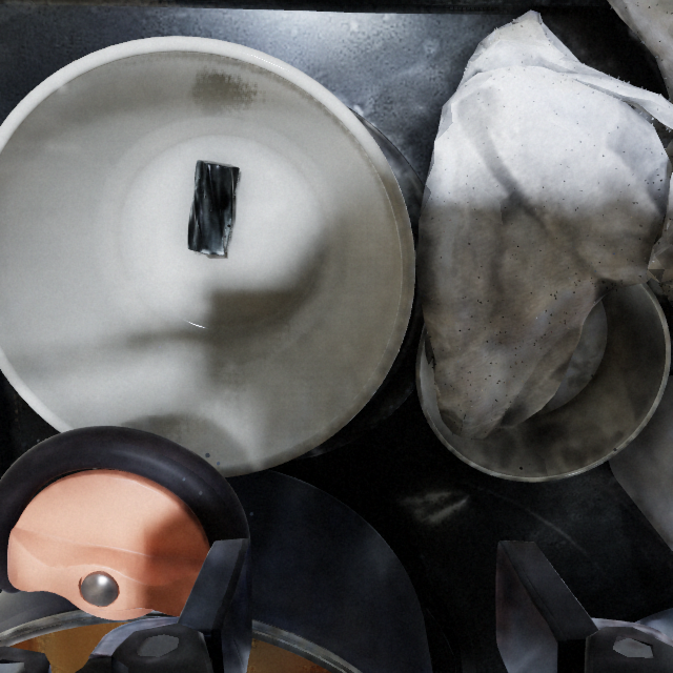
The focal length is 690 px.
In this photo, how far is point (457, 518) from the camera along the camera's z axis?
0.375 metres

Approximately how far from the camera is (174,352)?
1.029ft

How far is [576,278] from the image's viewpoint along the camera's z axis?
27.6 cm

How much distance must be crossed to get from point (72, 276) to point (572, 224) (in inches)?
8.08

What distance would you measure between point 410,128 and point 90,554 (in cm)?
22.3

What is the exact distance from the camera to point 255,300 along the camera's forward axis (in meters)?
0.319

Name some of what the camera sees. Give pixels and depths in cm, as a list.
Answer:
- white towel (525, 196): 26.7 cm

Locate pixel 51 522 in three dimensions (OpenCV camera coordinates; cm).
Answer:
(-8.6, 5.6, 20.6)

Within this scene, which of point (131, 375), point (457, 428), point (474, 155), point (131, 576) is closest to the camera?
point (131, 576)

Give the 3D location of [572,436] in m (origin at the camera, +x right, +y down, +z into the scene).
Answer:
(0.116, 0.050, 0.339)

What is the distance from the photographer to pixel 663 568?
1.253ft

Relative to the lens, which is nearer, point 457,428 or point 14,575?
point 14,575

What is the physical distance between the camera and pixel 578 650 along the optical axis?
9.7 centimetres

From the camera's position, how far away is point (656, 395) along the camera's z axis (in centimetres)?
30.7

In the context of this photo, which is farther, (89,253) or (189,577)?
(89,253)

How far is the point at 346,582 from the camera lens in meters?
0.286

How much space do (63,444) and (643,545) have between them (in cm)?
31.5

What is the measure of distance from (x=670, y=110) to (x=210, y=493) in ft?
0.737
